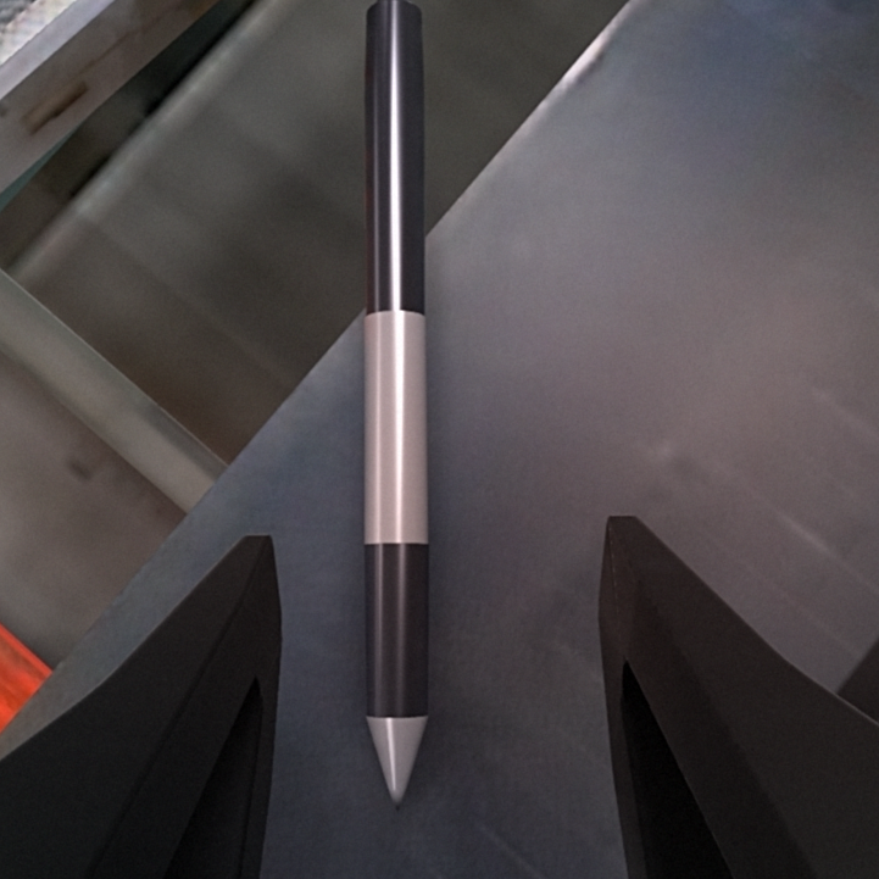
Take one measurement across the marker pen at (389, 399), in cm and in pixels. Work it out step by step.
Real size ≈ 1.0 cm
Endpoints: (364, 399), (426, 399)
Size in pixels = 426 − 364 = 62 px
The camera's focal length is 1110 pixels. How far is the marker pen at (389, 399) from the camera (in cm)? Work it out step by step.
Depth = focal length × real size ÷ size in pixels = 1110 × 1.0 ÷ 62 = 17.9 cm
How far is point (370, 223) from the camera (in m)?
0.19
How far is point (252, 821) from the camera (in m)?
0.10
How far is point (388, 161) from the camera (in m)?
0.19
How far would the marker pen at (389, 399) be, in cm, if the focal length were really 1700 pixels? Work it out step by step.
Depth = focal length × real size ÷ size in pixels = 1700 × 1.0 ÷ 62 = 27.4 cm
